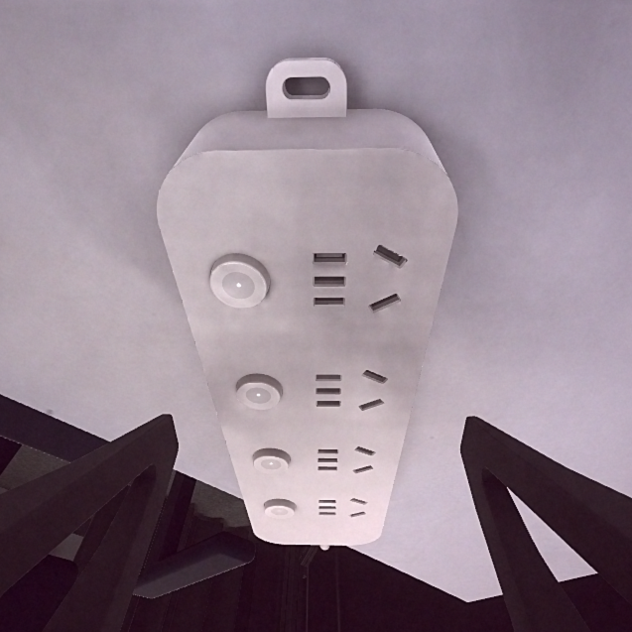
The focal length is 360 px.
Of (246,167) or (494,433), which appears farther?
(494,433)

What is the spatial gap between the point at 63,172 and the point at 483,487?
0.483 feet

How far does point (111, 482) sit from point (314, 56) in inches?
4.29

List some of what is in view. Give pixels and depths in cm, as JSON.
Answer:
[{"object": "white power strip", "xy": [334, 287], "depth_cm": 9.0}]

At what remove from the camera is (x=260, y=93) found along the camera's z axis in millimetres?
91

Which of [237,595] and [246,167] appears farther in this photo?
[237,595]

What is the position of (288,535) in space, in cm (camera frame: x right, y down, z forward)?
(-1.5, 11.5, 18.9)

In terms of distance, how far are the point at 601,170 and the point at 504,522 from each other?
0.323ft

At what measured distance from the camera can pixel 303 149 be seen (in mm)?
70

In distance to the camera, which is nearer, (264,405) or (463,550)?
(264,405)

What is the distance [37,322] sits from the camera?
0.463 feet

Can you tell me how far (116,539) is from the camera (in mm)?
90

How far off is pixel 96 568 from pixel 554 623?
10.3 centimetres

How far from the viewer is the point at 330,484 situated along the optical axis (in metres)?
0.15

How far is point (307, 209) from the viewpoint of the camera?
3.06 inches

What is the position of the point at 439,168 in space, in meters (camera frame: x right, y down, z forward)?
(0.025, -0.029, 0.072)

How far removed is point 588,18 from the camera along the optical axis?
8.0cm

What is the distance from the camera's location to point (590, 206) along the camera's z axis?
4.22 inches
